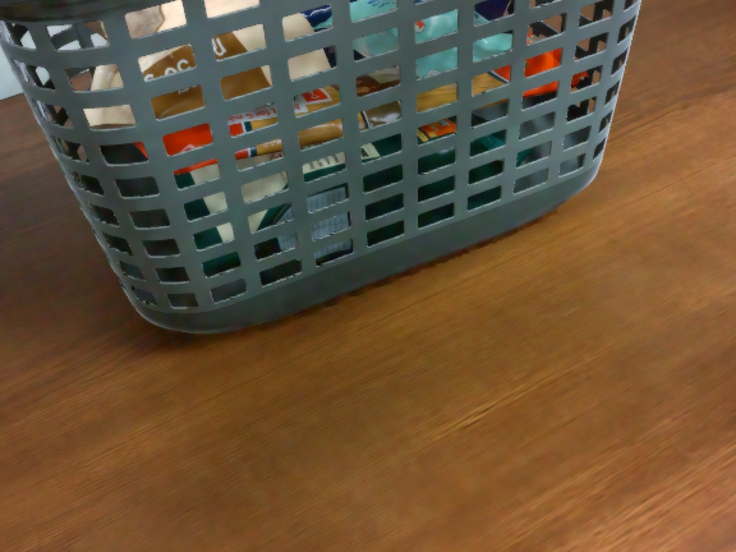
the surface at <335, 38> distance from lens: 17.9 in.
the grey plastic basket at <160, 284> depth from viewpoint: 20.7 in.
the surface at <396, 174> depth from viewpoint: 22.0 in.
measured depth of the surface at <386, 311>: 23.3 in.
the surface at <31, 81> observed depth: 23.0 in.
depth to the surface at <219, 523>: 18.8 in.
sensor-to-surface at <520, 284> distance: 23.6 in.
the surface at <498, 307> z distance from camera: 23.0 in.
